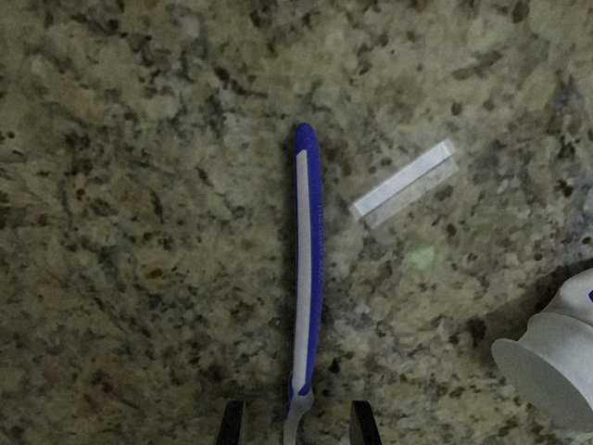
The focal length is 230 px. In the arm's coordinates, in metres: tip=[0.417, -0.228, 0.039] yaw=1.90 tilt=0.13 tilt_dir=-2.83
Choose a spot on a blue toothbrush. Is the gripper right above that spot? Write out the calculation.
Blue toothbrush: at (310, 165)
Spot straight below the gripper: (298, 402)
Error right in the image ~ 0.004 m
Error up in the image ~ 0.098 m
Image right, in the arm's axes = (cos(yaw), sin(yaw)) = (cos(1.90), sin(1.90)) = (-0.323, 0.946)
Image up, in the arm's axes = (-sin(yaw), cos(yaw)) = (-0.946, -0.323)
Move = error right * image right + error up * image up = 0.004 * (-0.323, 0.946) + 0.098 * (-0.946, -0.323) = (-0.094, -0.028) m
Target = tip + move = (0.417, -0.228) + (-0.094, -0.028) = (0.323, -0.256) m
Length of the move = sqrt((-0.094)**2 + (-0.028)**2) = 0.098 m
Lined up (within 0.02 m)? 0.098 >= 0.02, so no
